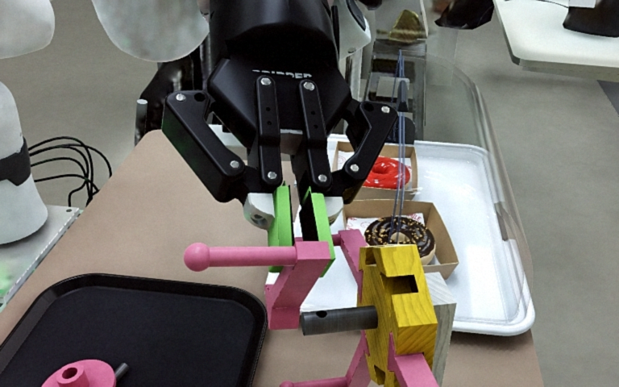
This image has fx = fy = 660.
Is the stand seen at (408, 312) nearer the camera than the surface at (343, 335), or is it the reverse?
Options: the stand seen at (408, 312) | the surface at (343, 335)
Answer: the stand seen at (408, 312)
What depth would a depth sensor at the camera report for the pink rod seen at (299, 276)?
Options: 54.8cm | 94.6cm | 31.8cm
Answer: 31.8cm
camera to the pink bar seen at (417, 376) distance pls
Options: 80.8cm | 123.7cm | 52.7cm | 34.4cm
Answer: 34.4cm
Give the depth of the surface at (122, 164) relative to the camera.
Options: 936.4cm | 452.8cm | 218.9cm | 105.8cm
Answer: 105.8cm
Taking the surface at (308, 41) as the reference, how far behind it is the surface at (70, 279) in depth?
Options: 41.1cm | 57.7cm
Answer: 41.1cm
